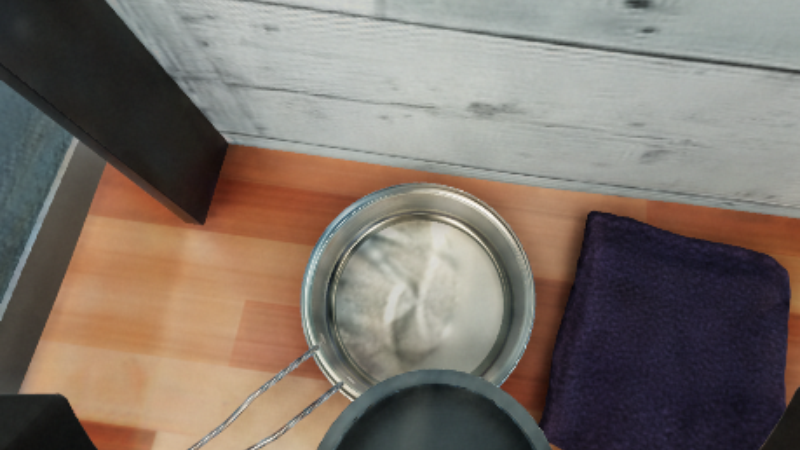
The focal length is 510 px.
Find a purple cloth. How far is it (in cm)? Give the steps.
Position in the image: (666, 403)
Edges: (557, 332), (785, 390)
Size in the image = √((785 - 557)² + (390 - 332)²) = 235 px
Actual size ≈ 10.1 cm
Depth = focal length · actual size / size in the image = 510 · 10.1 / 235 = 21.9 cm
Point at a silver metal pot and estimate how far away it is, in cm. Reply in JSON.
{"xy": [443, 290], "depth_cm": 24.5}
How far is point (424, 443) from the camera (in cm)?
13.7
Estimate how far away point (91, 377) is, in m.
0.228
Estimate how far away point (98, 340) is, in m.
0.233
